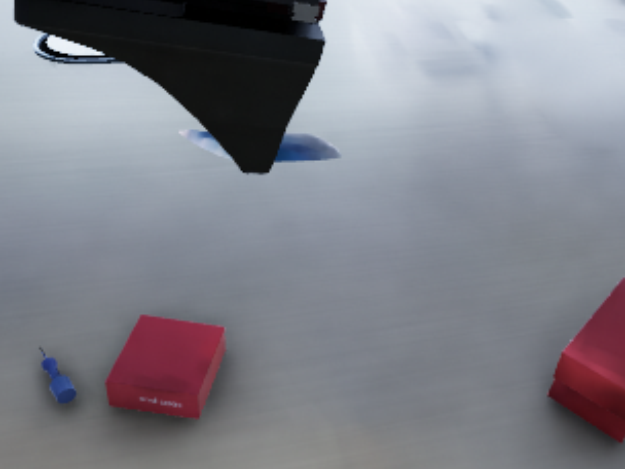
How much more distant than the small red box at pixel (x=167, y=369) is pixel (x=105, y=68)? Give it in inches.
9.4
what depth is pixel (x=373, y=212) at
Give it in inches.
18.1
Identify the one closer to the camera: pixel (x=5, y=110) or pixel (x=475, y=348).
pixel (x=475, y=348)
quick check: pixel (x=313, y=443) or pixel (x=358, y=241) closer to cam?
pixel (x=313, y=443)
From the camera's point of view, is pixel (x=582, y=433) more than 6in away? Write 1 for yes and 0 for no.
1
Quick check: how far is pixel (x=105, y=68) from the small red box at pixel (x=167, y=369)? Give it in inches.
12.4
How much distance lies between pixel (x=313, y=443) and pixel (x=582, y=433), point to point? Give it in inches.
4.9
